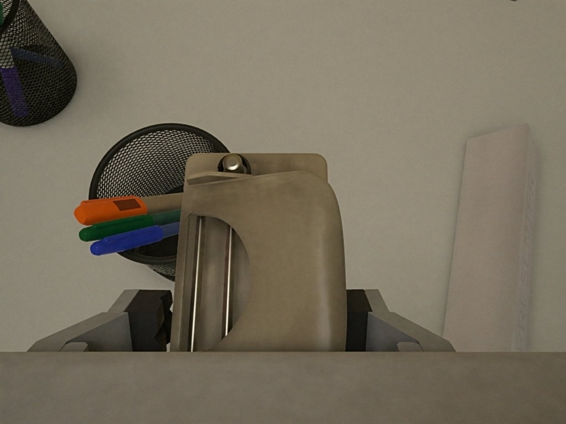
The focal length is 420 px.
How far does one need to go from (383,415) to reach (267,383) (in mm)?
22

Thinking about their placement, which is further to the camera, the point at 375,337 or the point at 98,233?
the point at 98,233

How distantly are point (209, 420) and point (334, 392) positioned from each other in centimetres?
2.3

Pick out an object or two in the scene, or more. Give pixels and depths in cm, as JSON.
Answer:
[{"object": "black mesh pen holder", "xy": [97, 176], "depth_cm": 25.2}, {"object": "blue pen", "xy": [137, 237], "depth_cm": 24.0}, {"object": "white tent name card", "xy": [504, 195], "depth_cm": 31.9}]

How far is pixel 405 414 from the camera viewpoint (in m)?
0.07

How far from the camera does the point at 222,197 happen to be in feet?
0.43

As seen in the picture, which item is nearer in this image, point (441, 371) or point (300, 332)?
point (441, 371)

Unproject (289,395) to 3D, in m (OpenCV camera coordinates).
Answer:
(0.001, 0.033, 0.077)

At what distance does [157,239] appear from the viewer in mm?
256

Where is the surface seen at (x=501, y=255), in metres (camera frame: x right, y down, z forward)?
(0.157, 0.031, 0.303)

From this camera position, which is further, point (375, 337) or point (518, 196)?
point (518, 196)

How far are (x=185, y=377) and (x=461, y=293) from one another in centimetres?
28.2

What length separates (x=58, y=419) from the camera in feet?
0.23

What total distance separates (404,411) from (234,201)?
77 mm

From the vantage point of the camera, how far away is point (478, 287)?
1.009 feet

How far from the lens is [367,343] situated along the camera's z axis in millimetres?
125

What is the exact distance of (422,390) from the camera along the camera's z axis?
0.257 feet

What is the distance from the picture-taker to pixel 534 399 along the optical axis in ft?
0.25
